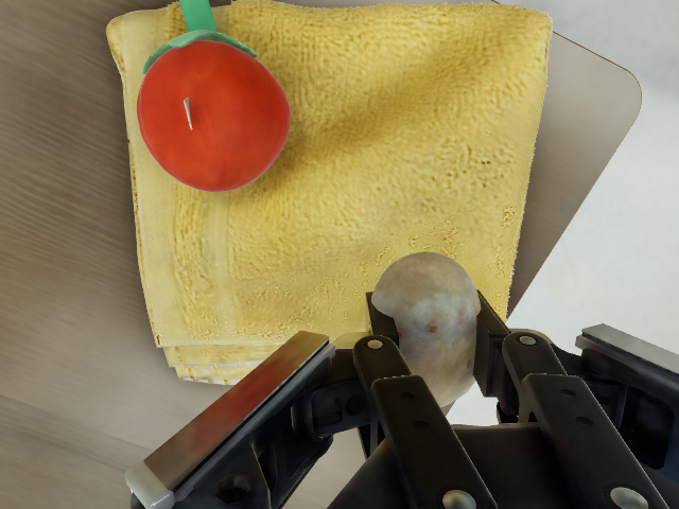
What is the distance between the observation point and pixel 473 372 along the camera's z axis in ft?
0.491

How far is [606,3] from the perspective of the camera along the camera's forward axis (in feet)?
2.666

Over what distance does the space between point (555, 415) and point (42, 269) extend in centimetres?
24.0

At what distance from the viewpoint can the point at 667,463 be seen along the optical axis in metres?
0.105

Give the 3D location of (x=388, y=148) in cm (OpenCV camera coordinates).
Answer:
(1.9, -4.1, 17.4)

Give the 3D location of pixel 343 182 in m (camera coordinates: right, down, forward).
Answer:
(0.001, -0.028, 0.179)

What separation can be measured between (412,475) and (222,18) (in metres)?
0.176

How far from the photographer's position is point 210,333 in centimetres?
21.5

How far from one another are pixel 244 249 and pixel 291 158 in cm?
4.3

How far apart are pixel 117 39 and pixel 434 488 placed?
18.8cm

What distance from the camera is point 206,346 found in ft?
0.726

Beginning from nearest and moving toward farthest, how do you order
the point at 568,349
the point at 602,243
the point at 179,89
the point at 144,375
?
the point at 179,89 < the point at 144,375 < the point at 602,243 < the point at 568,349

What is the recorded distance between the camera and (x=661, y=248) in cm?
95.4

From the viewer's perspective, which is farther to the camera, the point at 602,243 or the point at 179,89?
the point at 602,243

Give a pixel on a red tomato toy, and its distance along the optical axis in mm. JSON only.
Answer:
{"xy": [197, 100], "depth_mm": 137}

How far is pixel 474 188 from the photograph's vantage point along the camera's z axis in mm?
183

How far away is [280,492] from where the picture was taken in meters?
0.105

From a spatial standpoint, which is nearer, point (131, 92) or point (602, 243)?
point (131, 92)
